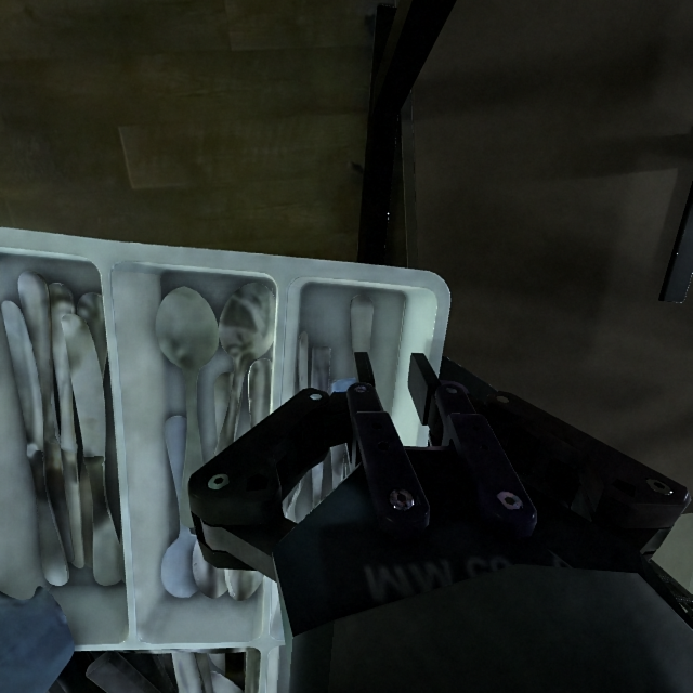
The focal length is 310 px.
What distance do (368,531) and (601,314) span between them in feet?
4.223

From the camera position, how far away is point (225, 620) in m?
0.241

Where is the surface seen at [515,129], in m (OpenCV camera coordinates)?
(0.478, -0.613, 0.881)

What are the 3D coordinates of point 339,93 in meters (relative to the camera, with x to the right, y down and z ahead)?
(-0.019, -0.669, 0.827)

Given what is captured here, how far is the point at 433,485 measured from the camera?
8.5cm

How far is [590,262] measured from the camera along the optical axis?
3.251 feet

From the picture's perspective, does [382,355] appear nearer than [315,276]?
No

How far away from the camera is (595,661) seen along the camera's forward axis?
3.3cm

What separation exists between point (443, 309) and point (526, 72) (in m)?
1.076

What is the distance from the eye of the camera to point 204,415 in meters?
0.231

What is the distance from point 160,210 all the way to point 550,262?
1.158 metres

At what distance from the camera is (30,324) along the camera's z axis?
198 mm

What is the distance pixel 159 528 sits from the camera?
235 mm

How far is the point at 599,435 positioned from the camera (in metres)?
1.145

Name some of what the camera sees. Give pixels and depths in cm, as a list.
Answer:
- knife [81, 369]: 20.6 cm
- spoon [246, 334]: 21.8 cm
- utensil [323, 382]: 22.8 cm

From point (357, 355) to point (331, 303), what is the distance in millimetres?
70

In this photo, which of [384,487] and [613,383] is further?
[613,383]

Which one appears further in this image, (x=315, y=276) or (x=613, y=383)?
(x=613, y=383)
